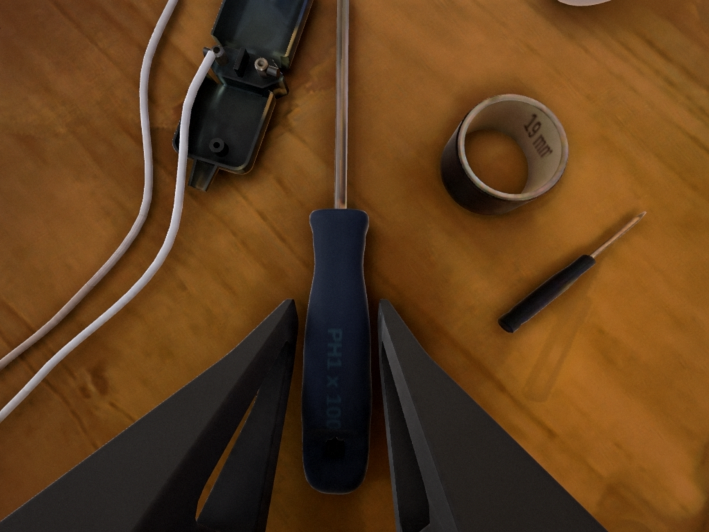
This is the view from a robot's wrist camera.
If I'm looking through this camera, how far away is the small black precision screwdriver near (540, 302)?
Approximately 98mm.
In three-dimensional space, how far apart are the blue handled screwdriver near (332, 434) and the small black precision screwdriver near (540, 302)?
Approximately 93mm.
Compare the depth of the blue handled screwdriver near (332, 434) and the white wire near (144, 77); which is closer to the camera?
The blue handled screwdriver.
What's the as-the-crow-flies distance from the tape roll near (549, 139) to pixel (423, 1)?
Approximately 89mm.
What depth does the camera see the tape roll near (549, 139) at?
Approximately 97mm.
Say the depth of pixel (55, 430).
Approximately 102mm.
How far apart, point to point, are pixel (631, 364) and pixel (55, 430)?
Approximately 242mm.
